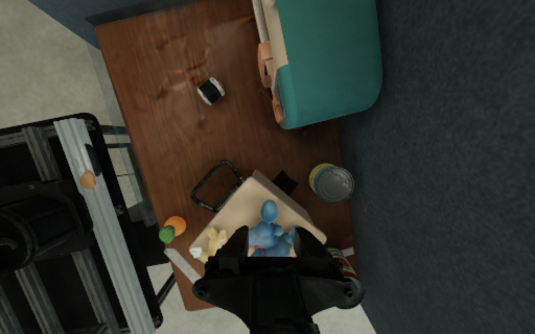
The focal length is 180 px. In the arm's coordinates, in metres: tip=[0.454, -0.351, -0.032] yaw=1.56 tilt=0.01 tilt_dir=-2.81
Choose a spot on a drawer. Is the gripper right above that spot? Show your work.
Drawer: at (206, 176)
Spot straight below the gripper: (270, 213)
Gap right in the picture ≈ -0.109 m
Gap up in the picture ≈ 0.025 m
Picture right, in the arm's axes = (cos(yaw), sin(yaw)) = (cos(1.56), sin(1.56)) = (0.011, 1.000)
Picture up, in the arm's axes = (-sin(yaw), cos(yaw)) = (-1.000, 0.011)
Move = gap right × picture right + gap up × picture up = -0.109 × (0.011, 1.000) + 0.025 × (-1.000, 0.011) = (-0.026, -0.109) m
New position = tip + move = (0.454, -0.351) + (-0.026, -0.109) = (0.428, -0.460) m
Length of the move = √((-0.026)² + (-0.109)²) = 0.112 m
Lined up (within 0.02 m)? 0.112 ≥ 0.02, so no
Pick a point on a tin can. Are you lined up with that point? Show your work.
Tin can: at (330, 186)
Spot straight below the gripper: (270, 213)
Gap right in the picture ≈ 0.102 m
Gap up in the picture ≈ 0.012 m
Picture right, in the arm's axes = (cos(yaw), sin(yaw)) = (cos(1.56), sin(1.56)) = (0.011, 1.000)
Picture up, in the arm's axes = (-sin(yaw), cos(yaw)) = (-1.000, 0.011)
Move = gap right × picture right + gap up × picture up = 0.102 × (0.011, 1.000) + 0.012 × (-1.000, 0.011) = (-0.011, 0.102) m
New position = tip + move = (0.454, -0.351) + (-0.011, 0.102) = (0.443, -0.249) m
Length of the move = √((-0.011)² + 0.102²) = 0.103 m
Lined up (within 0.02 m)? 0.103 ≥ 0.02, so no
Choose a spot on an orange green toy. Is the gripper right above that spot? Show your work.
Orange green toy: at (167, 235)
Spot straight below the gripper: (270, 213)
Gap right in the picture ≈ -0.184 m
Gap up in the picture ≈ -0.082 m
Picture right, in the arm's axes = (cos(yaw), sin(yaw)) = (cos(1.56), sin(1.56)) = (0.011, 1.000)
Picture up, in the arm's axes = (-sin(yaw), cos(yaw)) = (-1.000, 0.011)
Move = gap right × picture right + gap up × picture up = -0.184 × (0.011, 1.000) + (-0.082) × (-1.000, 0.011) = (0.080, -0.185) m
New position = tip + move = (0.454, -0.351) + (0.080, -0.185) = (0.534, -0.536) m
Length of the move = √(0.080² + (-0.185)²) = 0.202 m
Lined up (within 0.02 m)? 0.202 ≥ 0.02, so no
